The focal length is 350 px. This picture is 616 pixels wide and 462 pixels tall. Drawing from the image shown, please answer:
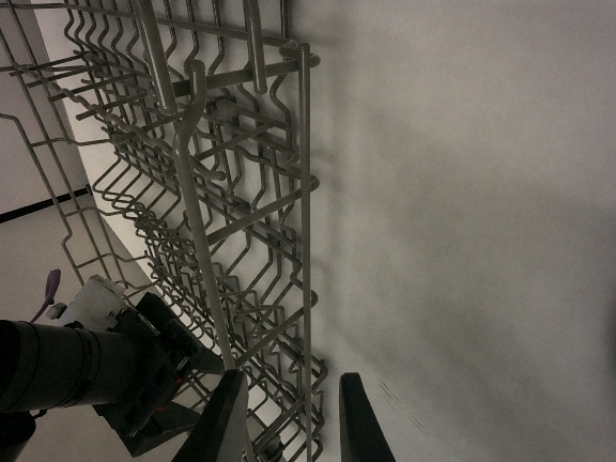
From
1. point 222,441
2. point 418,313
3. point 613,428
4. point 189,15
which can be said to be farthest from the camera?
point 189,15

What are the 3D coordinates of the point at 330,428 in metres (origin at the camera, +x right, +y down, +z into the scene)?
(0.024, 0.201, 0.360)

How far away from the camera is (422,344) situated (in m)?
0.207

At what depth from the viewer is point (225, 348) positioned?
0.559ft

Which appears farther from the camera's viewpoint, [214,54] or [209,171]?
[214,54]

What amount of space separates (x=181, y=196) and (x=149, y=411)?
0.661ft

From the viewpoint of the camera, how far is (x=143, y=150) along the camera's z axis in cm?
38.0

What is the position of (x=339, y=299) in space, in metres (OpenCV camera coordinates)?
(0.023, 0.049, 0.250)

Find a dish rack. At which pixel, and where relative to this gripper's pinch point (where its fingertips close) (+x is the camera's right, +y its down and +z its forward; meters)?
(158, 68), offset (-0.036, -0.102, -0.019)

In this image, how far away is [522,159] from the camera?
0.414 feet

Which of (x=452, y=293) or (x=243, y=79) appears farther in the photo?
(x=452, y=293)

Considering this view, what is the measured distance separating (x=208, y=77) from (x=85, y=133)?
56.4 cm

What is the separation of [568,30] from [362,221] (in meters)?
0.121

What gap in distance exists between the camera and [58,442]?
1.672 feet

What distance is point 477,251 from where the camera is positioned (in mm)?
155

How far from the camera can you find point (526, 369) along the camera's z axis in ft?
0.531

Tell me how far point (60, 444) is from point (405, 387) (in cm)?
52.9

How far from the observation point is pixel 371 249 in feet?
0.671
